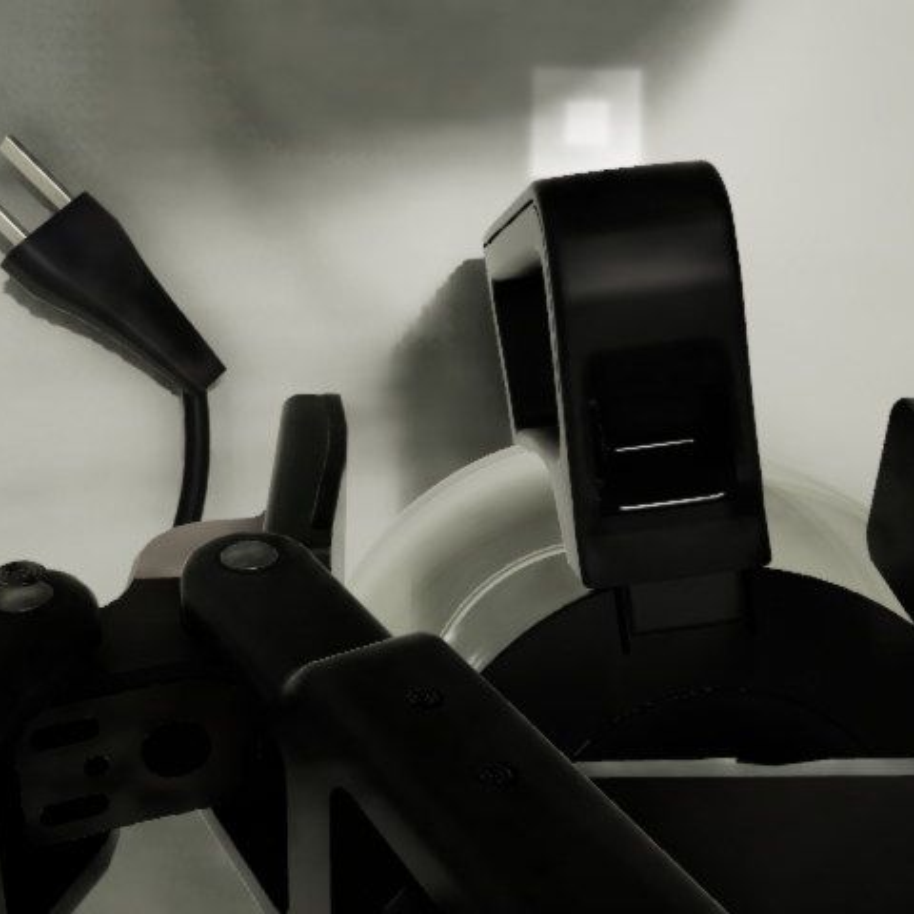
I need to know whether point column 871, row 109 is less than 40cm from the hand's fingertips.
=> Yes
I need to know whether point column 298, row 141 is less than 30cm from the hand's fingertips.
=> Yes
